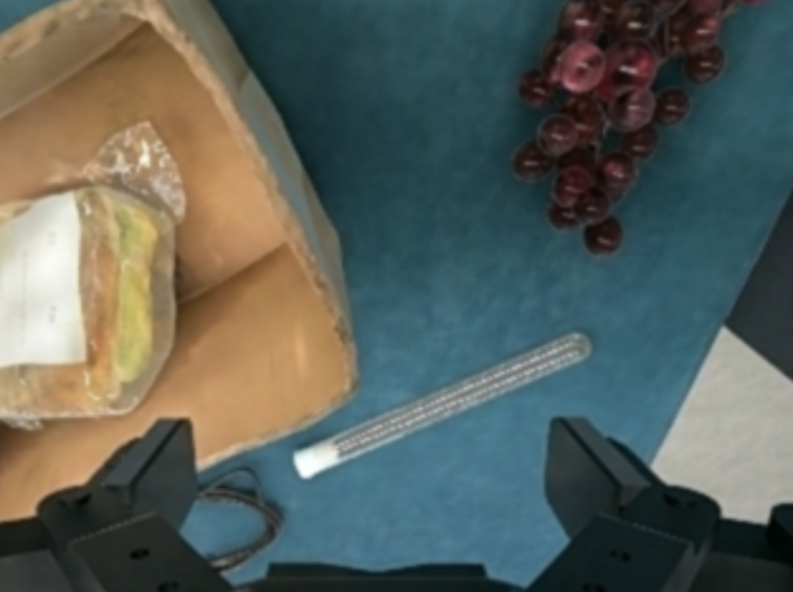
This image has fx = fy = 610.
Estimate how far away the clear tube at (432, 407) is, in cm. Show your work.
Actual size ≈ 19.0 cm
Edges: (317, 457), (590, 340)
Size in pixels = √((590 - 317)² + (457 - 340)²) = 297 px
Distance from the camera = focal length × actual size / size in pixels = 610 × 19.0 / 297 = 39.0 cm
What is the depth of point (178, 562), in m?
0.08
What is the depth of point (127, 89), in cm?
28.6
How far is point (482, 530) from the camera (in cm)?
49.4
